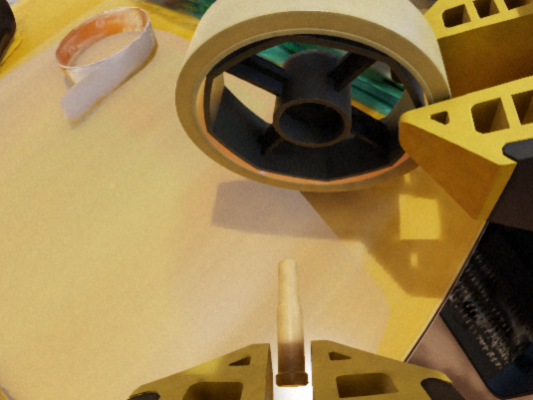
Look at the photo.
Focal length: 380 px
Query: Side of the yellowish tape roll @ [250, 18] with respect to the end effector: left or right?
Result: From what I can see, left.
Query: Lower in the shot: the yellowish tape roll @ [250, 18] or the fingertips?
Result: The fingertips are lower in the shot.
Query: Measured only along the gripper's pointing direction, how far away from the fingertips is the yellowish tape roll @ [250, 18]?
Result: 28 millimeters in the pointing direction.
